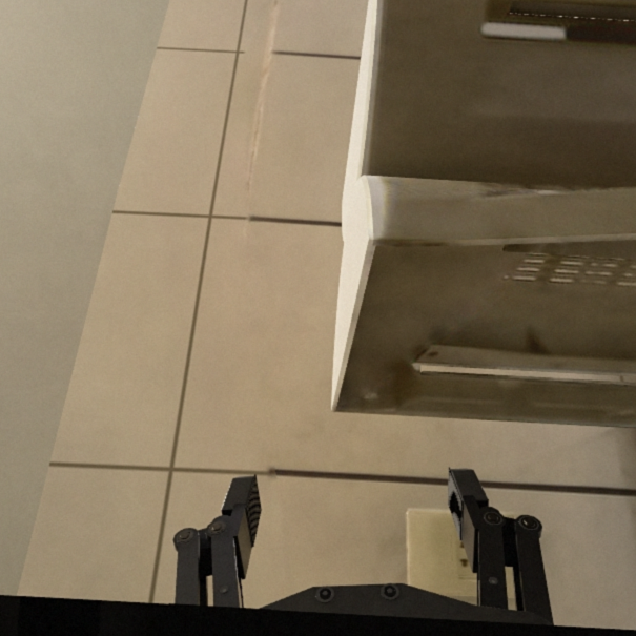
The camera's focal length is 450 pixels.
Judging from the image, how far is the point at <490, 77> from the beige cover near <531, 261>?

roughly 10.7 cm

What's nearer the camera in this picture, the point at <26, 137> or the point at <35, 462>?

the point at <35, 462>

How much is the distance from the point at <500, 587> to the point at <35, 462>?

roughly 51.3 cm

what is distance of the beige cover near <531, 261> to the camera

roughly 25.1 cm

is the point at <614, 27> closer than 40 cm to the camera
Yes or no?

yes

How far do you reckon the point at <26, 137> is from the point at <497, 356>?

roughly 69.9 cm

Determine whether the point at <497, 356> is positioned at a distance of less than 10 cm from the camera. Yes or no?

no

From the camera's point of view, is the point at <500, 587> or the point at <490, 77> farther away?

the point at <490, 77>

